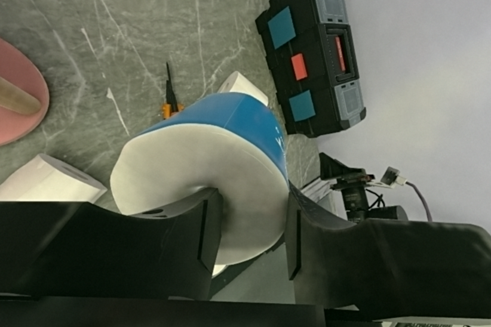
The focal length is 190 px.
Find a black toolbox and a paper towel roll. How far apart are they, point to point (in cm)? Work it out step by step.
Black toolbox: pixel (303, 78), depth: about 52.1 cm
Paper towel roll: pixel (166, 159), depth: about 9.9 cm
Gap across the image: about 26.4 cm
Depth gap = 52.1 - 9.9 = 42.2 cm
Straight-line distance = sqrt(gap across the image^2 + depth gap^2) = sqrt(26.4^2 + 42.2^2) = 49.8 cm
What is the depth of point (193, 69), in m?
0.470
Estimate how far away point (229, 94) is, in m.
0.162
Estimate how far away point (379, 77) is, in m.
0.601
